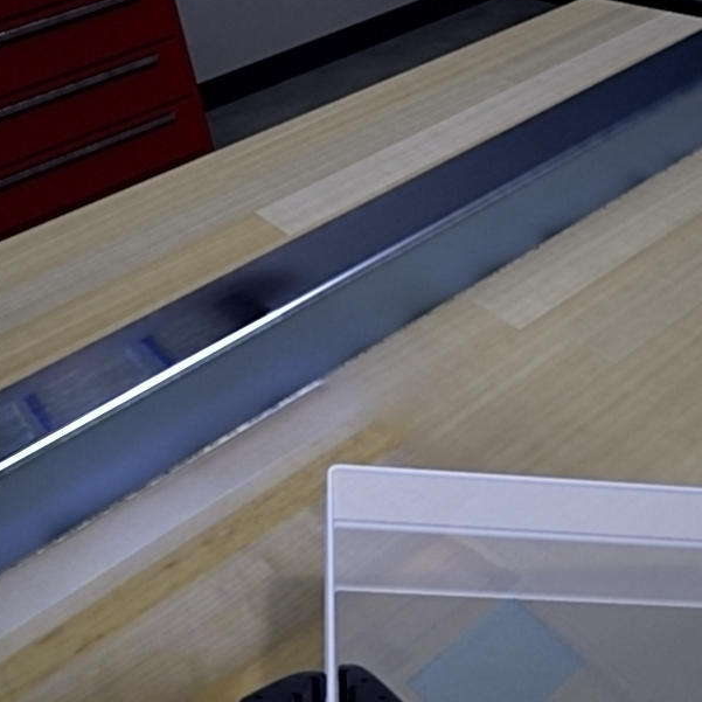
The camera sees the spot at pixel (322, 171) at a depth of 58.9 centimeters.
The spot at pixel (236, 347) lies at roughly 36.8 centimeters from the camera.
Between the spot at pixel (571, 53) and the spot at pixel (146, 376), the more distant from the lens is the spot at pixel (571, 53).
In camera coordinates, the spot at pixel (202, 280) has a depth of 49.9 centimeters.
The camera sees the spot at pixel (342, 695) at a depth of 19.5 centimeters.
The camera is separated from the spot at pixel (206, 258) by 51.8 centimeters.
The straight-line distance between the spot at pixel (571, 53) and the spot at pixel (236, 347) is 47.1 centimeters.
